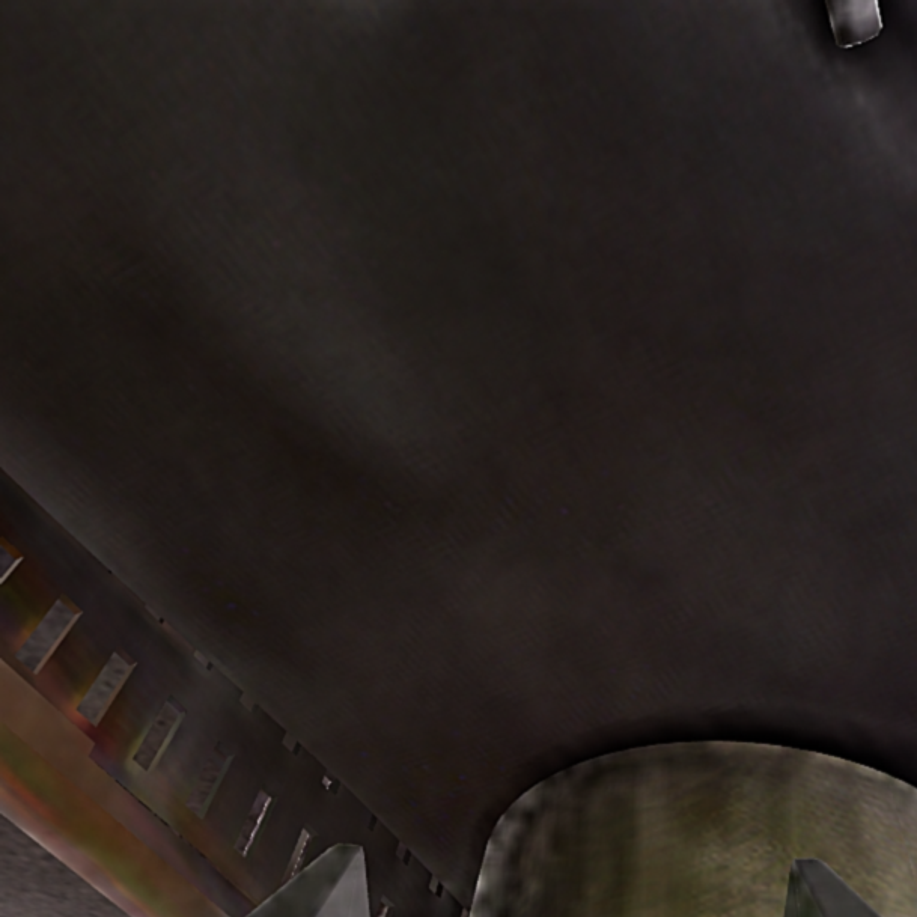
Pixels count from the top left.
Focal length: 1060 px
lateral correction for the spot at pixel <737, 907>: right
sideways alignment to the spot at pixel <652, 871> (centimeters): right by 1.6
jaw tip to the spot at pixel <565, 804> distance (centimeters): 19.9
the spot at pixel <652, 871> distance from lens (centimeters): 27.2
